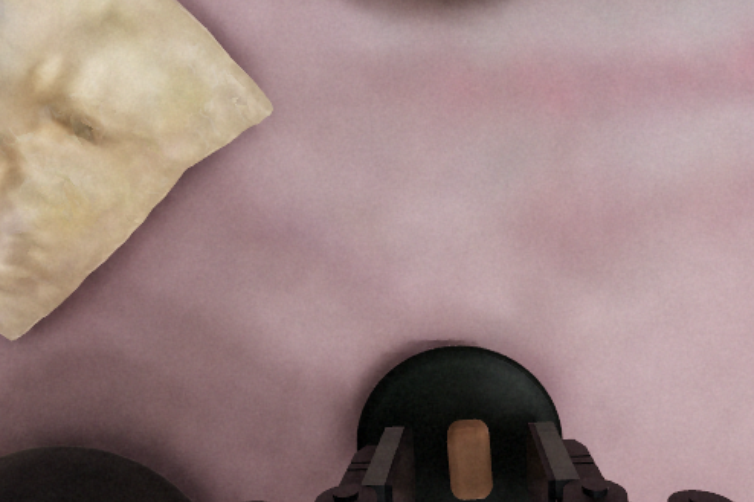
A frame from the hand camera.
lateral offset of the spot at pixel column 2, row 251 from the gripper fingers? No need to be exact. left 5 inches
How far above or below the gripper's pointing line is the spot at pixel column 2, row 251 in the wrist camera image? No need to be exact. up 2 inches
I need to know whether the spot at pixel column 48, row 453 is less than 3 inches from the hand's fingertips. no
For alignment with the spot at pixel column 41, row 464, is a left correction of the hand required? yes
